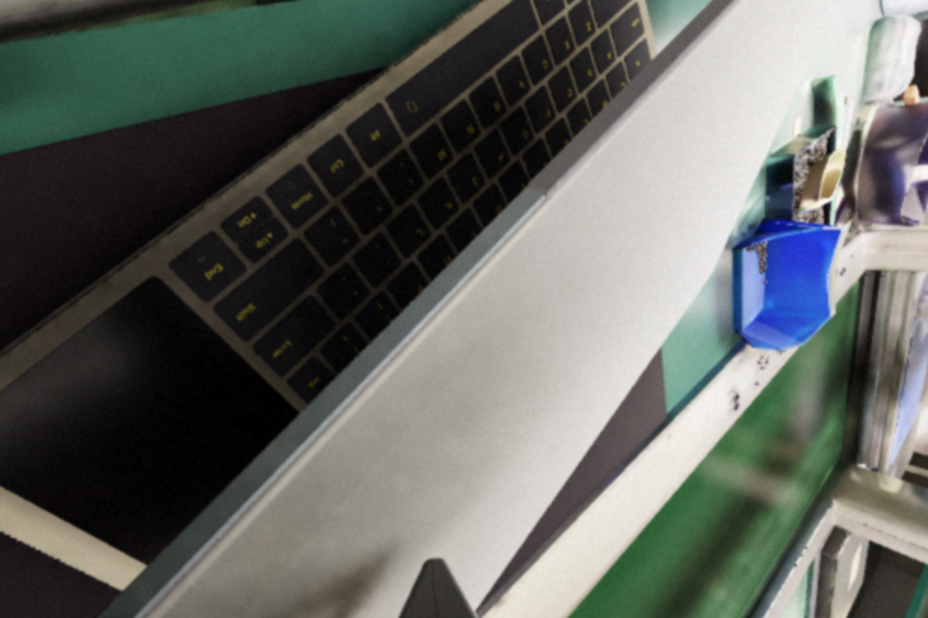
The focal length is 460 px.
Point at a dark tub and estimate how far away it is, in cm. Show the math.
Position in the image: (892, 188)
Opposite edges: (900, 105), (900, 225)
Apparent size = 225 − 105 = 120 px
Real size ≈ 14.0 cm
Depth = focal length × real size / apparent size = 460 × 14.0 / 120 = 53.7 cm
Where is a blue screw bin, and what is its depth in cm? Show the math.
Position in the image: (807, 259)
Opposite edges: (789, 348), (792, 220)
Apparent size = √((792 − 789)² + (348 − 220)²) = 128 px
Real size ≈ 11.7 cm
Depth = focal length × real size / apparent size = 460 × 11.7 / 128 = 42.0 cm
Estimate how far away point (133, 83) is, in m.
0.144
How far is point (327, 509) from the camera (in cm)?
7.6
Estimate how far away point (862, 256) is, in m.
0.635
